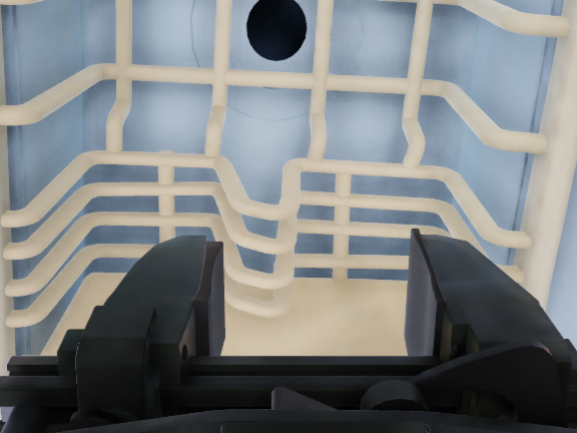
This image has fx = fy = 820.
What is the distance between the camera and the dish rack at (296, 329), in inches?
Somewhere near 8.2in.
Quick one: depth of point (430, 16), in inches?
Maybe 8.5in.
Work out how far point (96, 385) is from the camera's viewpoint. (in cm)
Somewhere near 12.1cm.
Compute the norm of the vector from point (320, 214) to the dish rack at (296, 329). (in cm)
approx 4.6cm
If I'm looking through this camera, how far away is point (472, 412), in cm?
Maybe 12.4cm.
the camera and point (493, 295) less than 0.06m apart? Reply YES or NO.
NO
